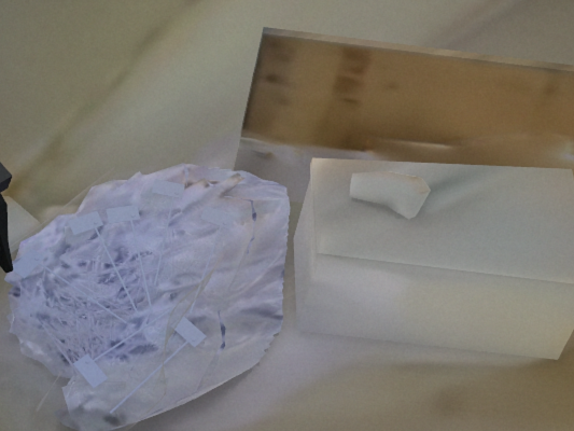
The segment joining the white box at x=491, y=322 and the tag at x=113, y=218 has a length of 0.48 metres.
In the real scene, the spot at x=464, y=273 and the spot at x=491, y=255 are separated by 0.05 metres, point to point.
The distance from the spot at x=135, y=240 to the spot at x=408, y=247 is 0.32 metres.
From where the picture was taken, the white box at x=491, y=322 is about 1.72 metres away.
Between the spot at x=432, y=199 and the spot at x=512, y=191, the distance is 0.11 metres.
